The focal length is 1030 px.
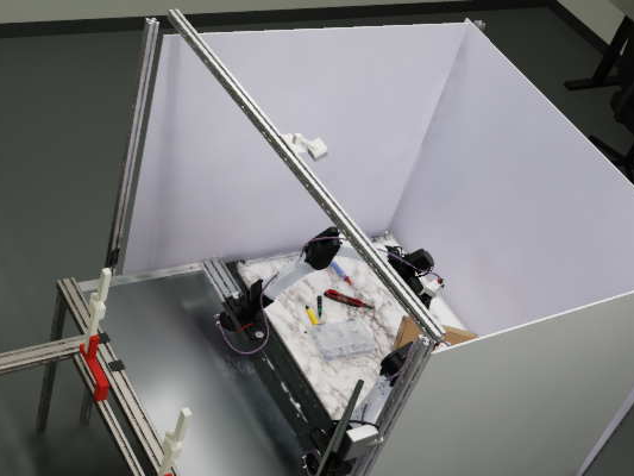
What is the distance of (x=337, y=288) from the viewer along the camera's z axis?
377.0 cm

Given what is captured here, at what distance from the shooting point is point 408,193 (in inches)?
157.23

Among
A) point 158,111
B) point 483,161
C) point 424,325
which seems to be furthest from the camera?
point 483,161

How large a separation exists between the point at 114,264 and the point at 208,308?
34.8 cm

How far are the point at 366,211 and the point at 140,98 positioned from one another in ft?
3.932

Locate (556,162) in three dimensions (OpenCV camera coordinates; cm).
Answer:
(76.8, -24.3, 331.7)

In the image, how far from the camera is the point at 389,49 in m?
3.459

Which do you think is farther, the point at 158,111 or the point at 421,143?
the point at 421,143

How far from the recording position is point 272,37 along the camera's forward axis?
3.171 meters

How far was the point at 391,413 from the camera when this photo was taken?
94.32 inches

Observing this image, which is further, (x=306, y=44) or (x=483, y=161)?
(x=483, y=161)

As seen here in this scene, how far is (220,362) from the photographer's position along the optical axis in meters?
3.348

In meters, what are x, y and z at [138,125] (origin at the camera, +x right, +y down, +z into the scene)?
(-0.541, -0.341, 3.132)

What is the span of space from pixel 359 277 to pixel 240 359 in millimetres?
671

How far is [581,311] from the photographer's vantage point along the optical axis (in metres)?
2.568

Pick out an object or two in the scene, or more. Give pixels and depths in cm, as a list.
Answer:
- clear plastic compartment box (357, 344): 351.8 cm

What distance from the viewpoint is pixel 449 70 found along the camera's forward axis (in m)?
3.682

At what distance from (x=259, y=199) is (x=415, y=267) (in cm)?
61.2
